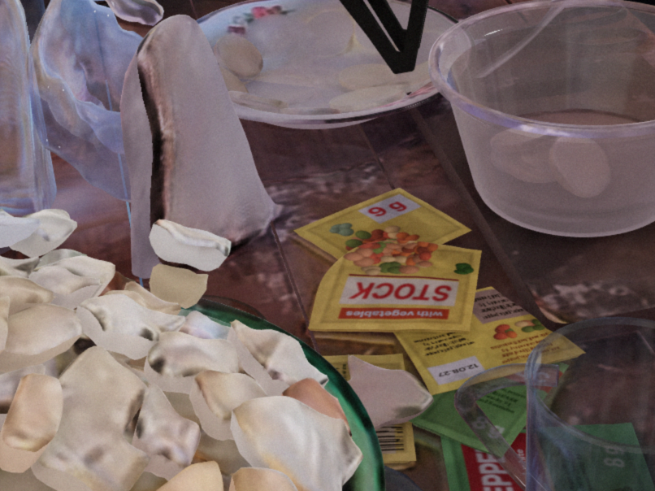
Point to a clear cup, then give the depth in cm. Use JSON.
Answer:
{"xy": [652, 462], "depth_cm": 42.9}

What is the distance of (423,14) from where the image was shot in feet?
2.75

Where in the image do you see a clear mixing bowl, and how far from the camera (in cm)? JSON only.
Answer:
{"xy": [598, 128], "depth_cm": 65.0}

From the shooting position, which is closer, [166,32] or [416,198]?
[166,32]

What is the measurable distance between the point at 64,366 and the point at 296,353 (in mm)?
89

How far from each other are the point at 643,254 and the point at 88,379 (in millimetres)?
386

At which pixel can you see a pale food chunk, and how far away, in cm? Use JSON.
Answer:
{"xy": [95, 412], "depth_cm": 41.2}

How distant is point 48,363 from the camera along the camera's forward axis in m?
0.45

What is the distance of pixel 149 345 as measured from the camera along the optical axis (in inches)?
17.80

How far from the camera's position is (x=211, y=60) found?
69.7 centimetres

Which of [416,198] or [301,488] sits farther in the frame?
[416,198]

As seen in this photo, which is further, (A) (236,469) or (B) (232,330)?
(B) (232,330)

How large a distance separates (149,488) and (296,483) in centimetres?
4.9

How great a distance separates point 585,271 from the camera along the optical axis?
0.69 metres

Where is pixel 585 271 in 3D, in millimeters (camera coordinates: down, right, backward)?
(14, 143, -696)

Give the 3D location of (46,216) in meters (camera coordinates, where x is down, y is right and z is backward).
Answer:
(-0.012, -0.114, -0.514)

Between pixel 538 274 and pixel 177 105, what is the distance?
21.9cm

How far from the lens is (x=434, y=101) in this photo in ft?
2.88

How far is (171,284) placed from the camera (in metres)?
0.51

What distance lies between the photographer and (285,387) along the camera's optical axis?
1.552ft
